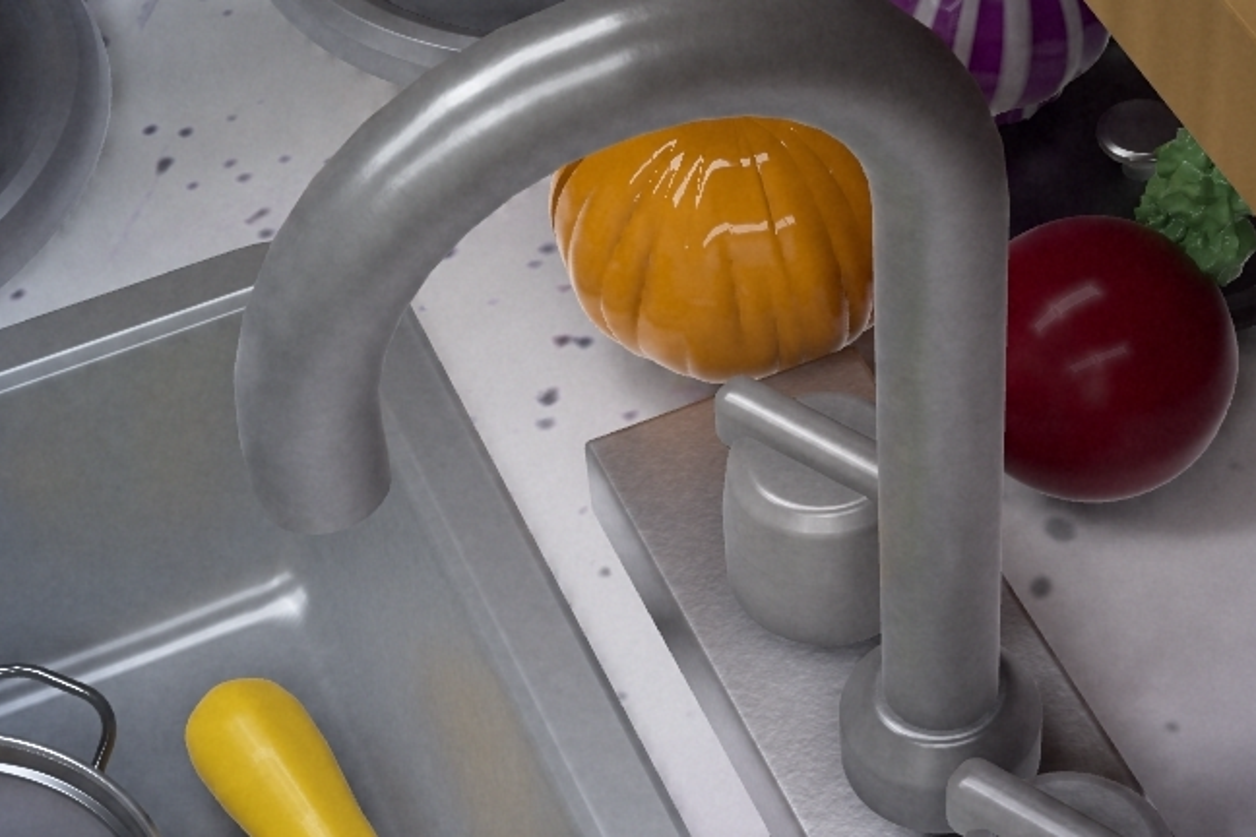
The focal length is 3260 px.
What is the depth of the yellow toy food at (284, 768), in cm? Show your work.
Physical size ≈ 2.1 cm
Opposite edges: (224, 809), (325, 742)
Size in the image = √((325 − 224)² + (809 − 742)²) = 121 px
Distance = focal length × physical size / size in the image = 3260 × 2.1 / 121 = 56.6 cm
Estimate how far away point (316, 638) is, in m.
0.61
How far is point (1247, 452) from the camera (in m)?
0.55
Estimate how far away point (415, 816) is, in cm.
57.8
